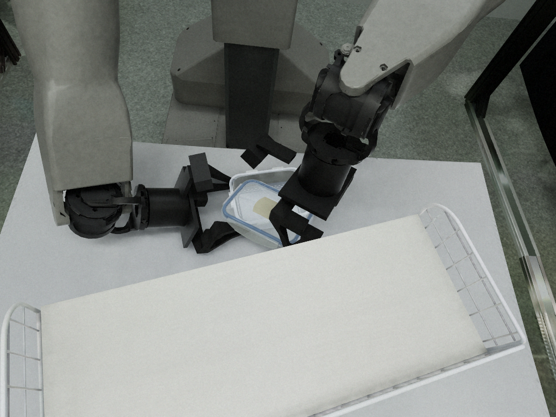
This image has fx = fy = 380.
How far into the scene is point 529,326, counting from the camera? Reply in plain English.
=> Maybe 1264mm.
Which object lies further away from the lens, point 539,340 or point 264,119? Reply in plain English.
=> Point 539,340 is the more distant one.
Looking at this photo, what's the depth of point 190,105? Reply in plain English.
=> Approximately 1214mm.
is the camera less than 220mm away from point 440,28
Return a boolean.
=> false
